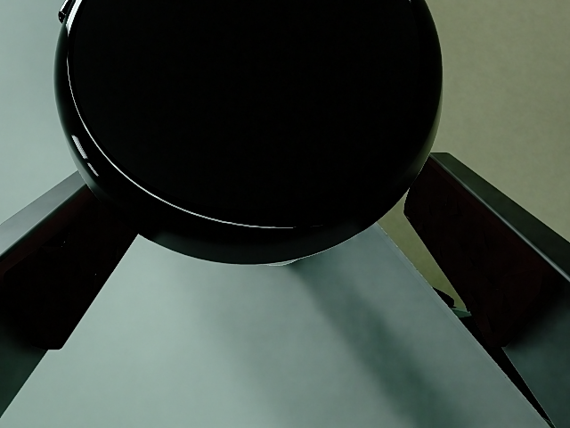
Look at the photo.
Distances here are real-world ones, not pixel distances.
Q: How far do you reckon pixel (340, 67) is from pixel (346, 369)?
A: 12.7 centimetres
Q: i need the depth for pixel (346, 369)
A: 12.2 centimetres
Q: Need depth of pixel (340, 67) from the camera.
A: 2.7 centimetres
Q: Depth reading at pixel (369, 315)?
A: 12.7 centimetres
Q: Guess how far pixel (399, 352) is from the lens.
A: 12.4 centimetres
